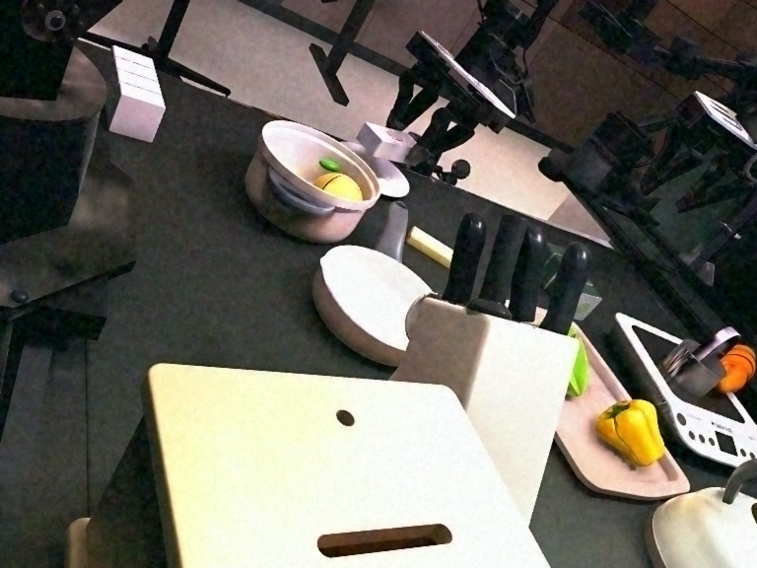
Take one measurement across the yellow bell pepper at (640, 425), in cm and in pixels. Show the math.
Actual size ≈ 4.7 cm
Edges: (617, 449), (656, 410)
Size in pixels = √((656 − 617)² + (449 − 410)²) = 55 px
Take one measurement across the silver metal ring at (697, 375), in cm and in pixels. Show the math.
Actual size ≈ 7.7 cm
Edges: (678, 383), (735, 329)
Size in pixels = √((735 − 678)² + (383 − 329)²) = 79 px
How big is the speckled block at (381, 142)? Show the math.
Actual size ≈ 5.9 cm
Edges: (357, 136), (409, 150)
Size in pixels = √((409 − 357)² + (150 − 136)²) = 54 px
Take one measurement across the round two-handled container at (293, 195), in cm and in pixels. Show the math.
Actual size ≈ 10.4 cm
Edges: (255, 152), (361, 216)
Size in pixels = √((361 − 255)² + (216 − 152)²) = 124 px
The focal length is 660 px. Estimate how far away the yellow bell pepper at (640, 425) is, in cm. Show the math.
Depth = focal length × actual size / size in pixels = 660 × 4.7 / 55 = 56.4 cm
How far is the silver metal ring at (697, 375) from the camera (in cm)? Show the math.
Depth = focal length × actual size / size in pixels = 660 × 7.7 / 79 = 64.3 cm
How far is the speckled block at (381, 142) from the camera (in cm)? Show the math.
Depth = focal length × actual size / size in pixels = 660 × 5.9 / 54 = 72.1 cm
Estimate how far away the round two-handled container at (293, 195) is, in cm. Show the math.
Depth = focal length × actual size / size in pixels = 660 × 10.4 / 124 = 55.4 cm
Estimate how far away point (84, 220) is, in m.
0.392
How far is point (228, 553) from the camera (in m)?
0.196
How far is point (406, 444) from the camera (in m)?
0.274
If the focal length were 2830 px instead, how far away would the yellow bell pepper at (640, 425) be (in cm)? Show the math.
Depth = focal length × actual size / size in pixels = 2830 × 4.7 / 55 = 241.8 cm
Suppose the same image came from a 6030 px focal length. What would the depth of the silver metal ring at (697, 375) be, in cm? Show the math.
Depth = focal length × actual size / size in pixels = 6030 × 7.7 / 79 = 587.7 cm
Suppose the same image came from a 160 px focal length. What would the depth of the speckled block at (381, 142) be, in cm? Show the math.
Depth = focal length × actual size / size in pixels = 160 × 5.9 / 54 = 17.5 cm
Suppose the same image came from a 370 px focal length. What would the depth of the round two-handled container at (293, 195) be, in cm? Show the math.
Depth = focal length × actual size / size in pixels = 370 × 10.4 / 124 = 31.0 cm
